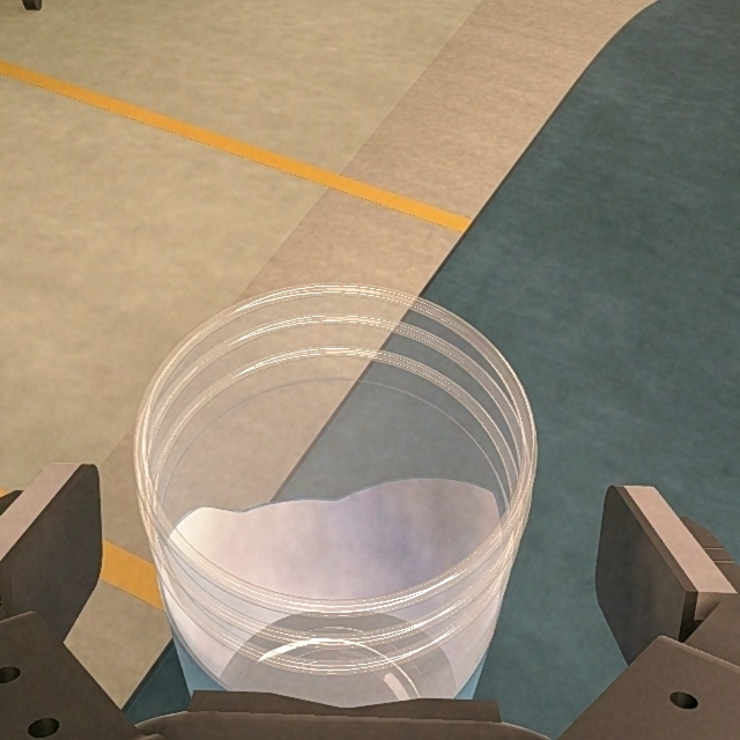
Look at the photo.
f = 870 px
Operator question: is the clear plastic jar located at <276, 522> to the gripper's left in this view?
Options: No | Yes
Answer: Yes
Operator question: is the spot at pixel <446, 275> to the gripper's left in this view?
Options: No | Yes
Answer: No
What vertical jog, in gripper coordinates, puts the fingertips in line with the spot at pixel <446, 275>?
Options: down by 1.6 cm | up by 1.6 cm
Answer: up by 1.6 cm
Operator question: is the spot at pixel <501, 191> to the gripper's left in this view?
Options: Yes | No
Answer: No
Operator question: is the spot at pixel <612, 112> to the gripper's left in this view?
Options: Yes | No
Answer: No
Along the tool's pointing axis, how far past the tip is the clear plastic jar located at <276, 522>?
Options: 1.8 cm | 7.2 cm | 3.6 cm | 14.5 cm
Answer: 1.8 cm
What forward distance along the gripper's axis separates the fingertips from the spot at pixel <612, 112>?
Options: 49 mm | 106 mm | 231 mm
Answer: 231 mm
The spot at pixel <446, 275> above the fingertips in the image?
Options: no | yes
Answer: yes
